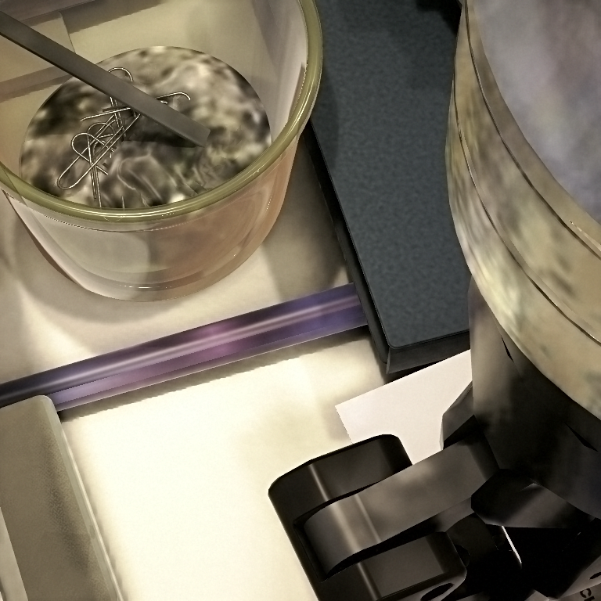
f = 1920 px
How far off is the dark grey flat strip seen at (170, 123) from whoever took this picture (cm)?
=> around 46.5 cm
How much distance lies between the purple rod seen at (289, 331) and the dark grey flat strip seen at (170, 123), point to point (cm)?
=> around 5.8 cm
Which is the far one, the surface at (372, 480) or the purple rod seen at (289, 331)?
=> the purple rod seen at (289, 331)
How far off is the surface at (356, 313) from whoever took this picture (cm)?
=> around 46.6 cm
